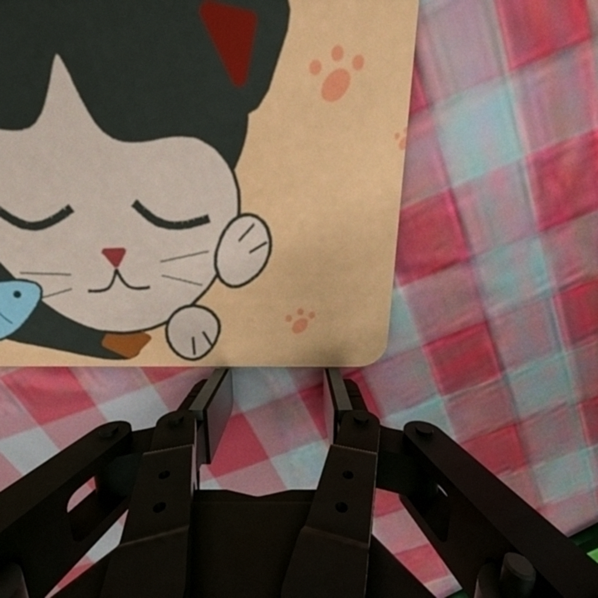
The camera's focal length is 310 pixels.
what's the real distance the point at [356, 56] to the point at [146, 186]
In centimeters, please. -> About 9.0 centimeters, straight-line.
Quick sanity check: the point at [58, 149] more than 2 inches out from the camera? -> Yep.
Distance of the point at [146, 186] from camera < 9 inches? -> Yep.
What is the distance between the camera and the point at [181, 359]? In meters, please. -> The camera is 0.140 meters from the point at [181, 359].
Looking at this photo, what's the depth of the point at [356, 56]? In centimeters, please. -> Around 10.9 centimeters.
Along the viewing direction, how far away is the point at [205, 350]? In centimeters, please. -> About 13.9 centimeters.
